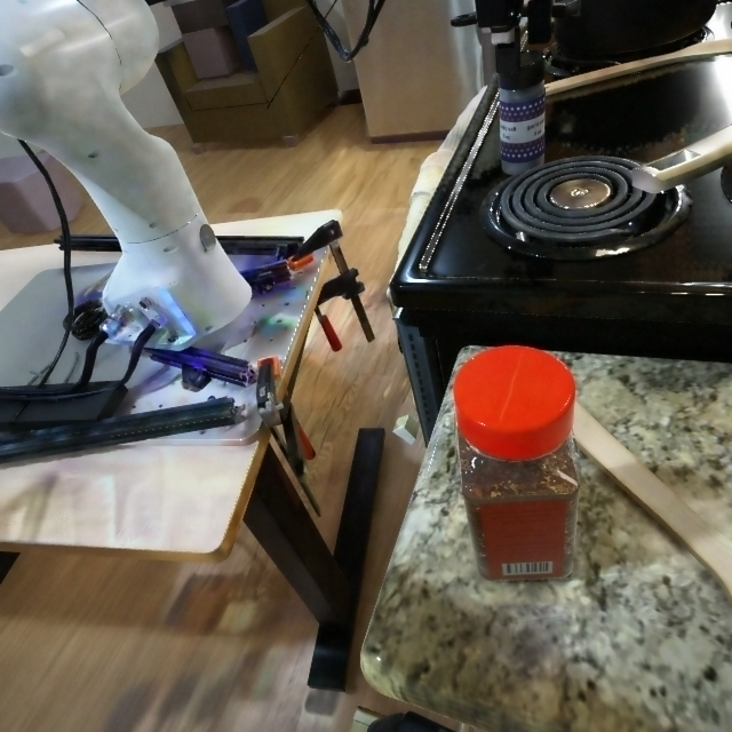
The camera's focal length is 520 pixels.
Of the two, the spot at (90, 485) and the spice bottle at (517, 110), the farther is the spot at (90, 485).
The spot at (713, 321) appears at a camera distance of 383 millimetres.
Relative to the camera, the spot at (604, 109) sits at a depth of 639 millimetres.
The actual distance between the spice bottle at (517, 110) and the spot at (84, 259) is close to 927 millimetres.
